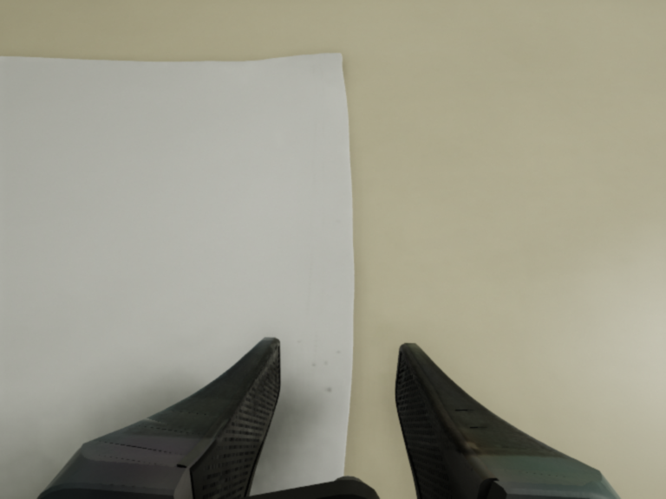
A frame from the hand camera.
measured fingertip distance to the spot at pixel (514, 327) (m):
0.102
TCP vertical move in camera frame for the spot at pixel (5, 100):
up
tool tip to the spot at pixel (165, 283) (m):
0.111
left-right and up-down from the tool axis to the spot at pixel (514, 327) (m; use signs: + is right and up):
[0.090, -0.010]
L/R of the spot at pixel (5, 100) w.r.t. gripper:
left
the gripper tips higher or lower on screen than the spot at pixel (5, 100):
lower
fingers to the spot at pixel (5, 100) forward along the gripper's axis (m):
0.157
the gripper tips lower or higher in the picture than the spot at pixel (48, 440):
higher
